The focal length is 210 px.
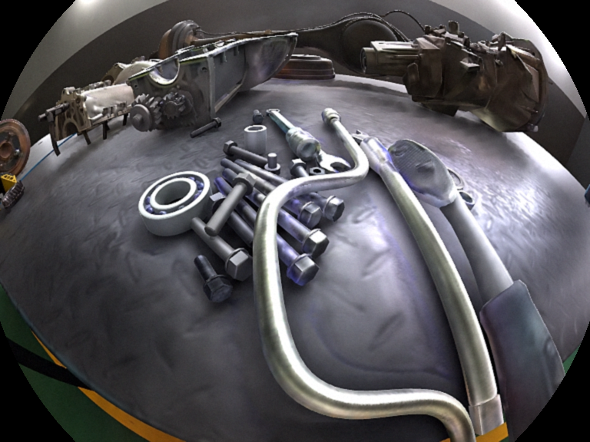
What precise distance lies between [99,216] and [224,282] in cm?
14.7

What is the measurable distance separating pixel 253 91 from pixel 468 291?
526 millimetres

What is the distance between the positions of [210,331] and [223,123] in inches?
10.34

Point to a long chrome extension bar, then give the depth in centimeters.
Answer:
(463, 321), 6.7 centimeters

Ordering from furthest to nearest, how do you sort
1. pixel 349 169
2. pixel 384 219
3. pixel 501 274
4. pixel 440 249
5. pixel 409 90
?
pixel 409 90
pixel 349 169
pixel 384 219
pixel 440 249
pixel 501 274

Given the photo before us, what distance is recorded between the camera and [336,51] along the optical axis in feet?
1.76

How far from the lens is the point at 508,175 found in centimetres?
20.6

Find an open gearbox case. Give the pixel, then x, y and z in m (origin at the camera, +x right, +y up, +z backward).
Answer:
(184, 89), at (-0.141, 0.169, -0.214)

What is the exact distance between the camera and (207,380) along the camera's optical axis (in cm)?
6.4

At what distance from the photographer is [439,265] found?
8.9 cm

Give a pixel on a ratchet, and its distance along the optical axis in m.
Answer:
[422,172], 0.128 m

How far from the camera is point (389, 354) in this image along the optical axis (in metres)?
0.07

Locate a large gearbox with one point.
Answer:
(470, 84)

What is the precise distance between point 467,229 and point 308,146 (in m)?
0.14

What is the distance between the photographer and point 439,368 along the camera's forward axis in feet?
0.21

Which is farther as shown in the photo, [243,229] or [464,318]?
[243,229]

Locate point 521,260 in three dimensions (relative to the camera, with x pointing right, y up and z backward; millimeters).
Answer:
(181, -32, -100)

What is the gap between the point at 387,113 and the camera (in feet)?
1.08

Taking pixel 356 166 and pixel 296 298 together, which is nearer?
pixel 296 298

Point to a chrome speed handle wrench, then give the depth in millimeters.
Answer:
(298, 387), 48 millimeters

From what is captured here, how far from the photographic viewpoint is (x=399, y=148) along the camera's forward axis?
0.500 feet

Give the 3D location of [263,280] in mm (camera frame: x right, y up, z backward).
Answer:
(-11, -21, -73)
